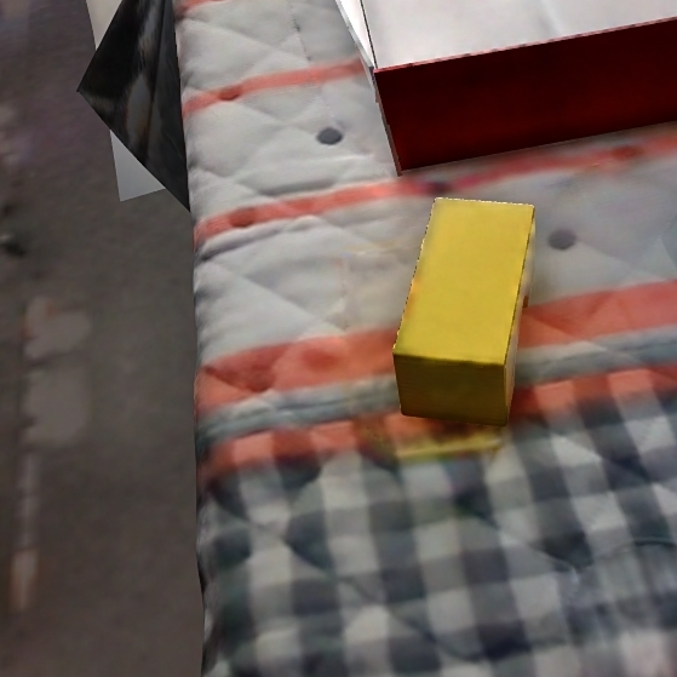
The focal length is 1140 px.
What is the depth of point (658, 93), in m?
0.369
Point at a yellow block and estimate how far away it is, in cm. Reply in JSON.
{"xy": [493, 265], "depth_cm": 30.6}
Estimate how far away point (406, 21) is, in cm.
42.9
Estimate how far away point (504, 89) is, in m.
0.359
